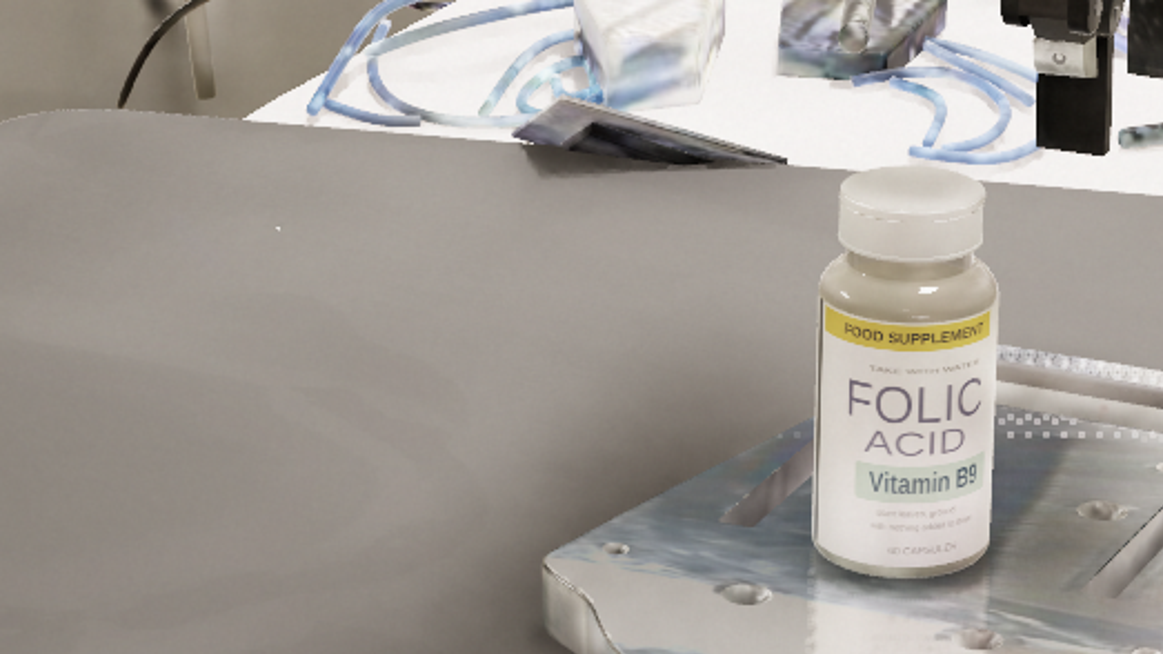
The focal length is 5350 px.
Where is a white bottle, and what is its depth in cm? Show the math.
Location: (939, 394)
Edges: (901, 578), (909, 262)
Size in the image = sqrt((909 - 901)^2 + (578 - 262)^2) = 316 px
Physical size: about 9.0 cm
Depth = focal length * physical size / size in the image = 5350 * 9.0 / 316 = 152.4 cm
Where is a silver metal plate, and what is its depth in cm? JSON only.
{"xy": [1128, 597], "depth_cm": 149.2}
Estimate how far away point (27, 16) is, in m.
2.92
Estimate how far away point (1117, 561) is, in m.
1.52
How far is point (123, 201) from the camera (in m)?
1.83
